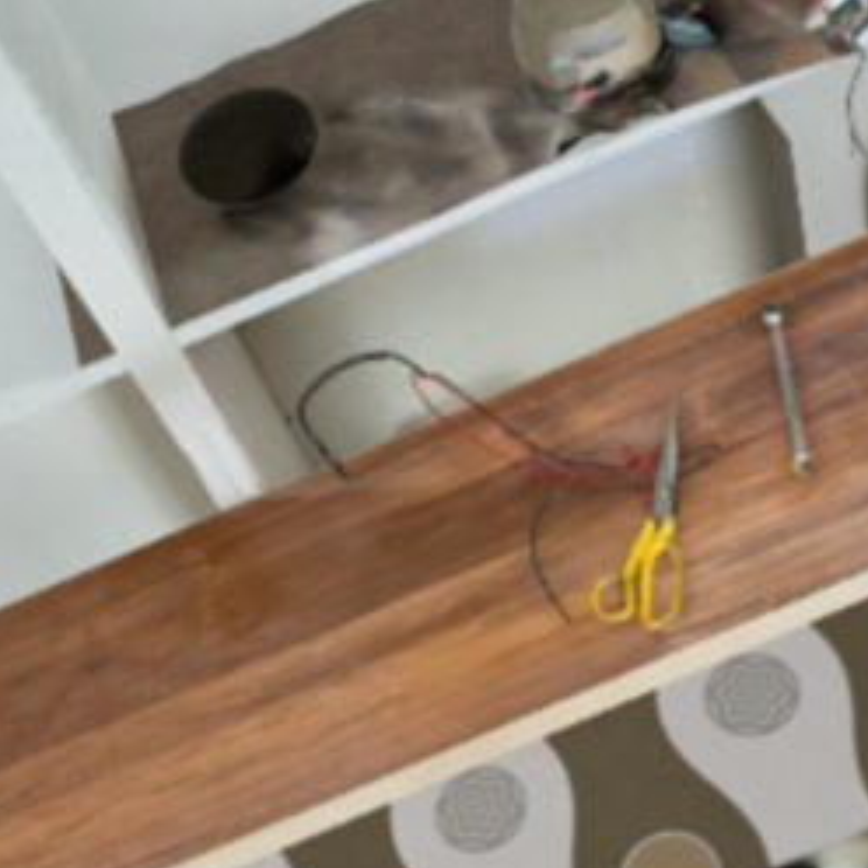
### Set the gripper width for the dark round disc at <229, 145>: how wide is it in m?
0.12

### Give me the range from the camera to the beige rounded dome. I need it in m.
1.26

